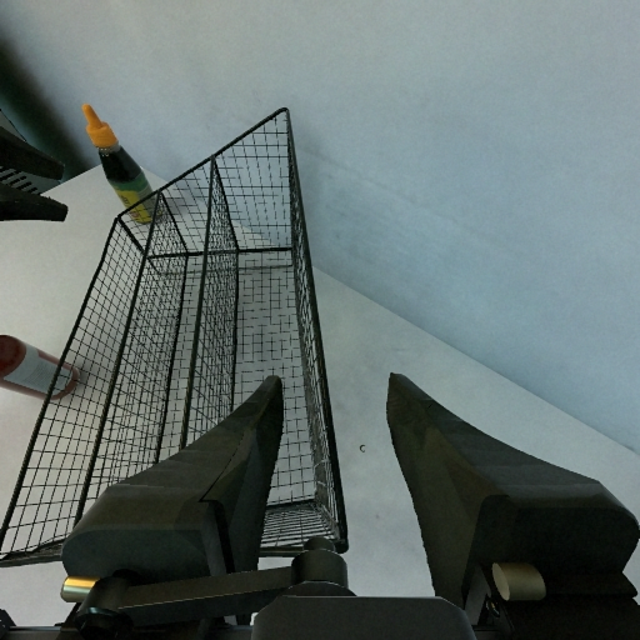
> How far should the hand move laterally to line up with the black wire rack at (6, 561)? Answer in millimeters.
Left 215 millimeters
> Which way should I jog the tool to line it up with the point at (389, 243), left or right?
Right
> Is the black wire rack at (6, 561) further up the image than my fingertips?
No
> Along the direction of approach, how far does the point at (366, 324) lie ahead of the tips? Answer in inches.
12 inches
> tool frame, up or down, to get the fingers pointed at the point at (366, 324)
Down
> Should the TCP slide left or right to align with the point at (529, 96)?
Right
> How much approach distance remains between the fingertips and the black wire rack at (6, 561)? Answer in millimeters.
17 millimeters
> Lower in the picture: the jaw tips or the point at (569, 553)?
The point at (569, 553)
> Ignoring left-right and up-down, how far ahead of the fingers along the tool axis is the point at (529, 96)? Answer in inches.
5 inches
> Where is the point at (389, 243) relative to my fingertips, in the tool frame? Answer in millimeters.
Right 79 millimeters, then up 37 millimeters, then forward 269 millimeters
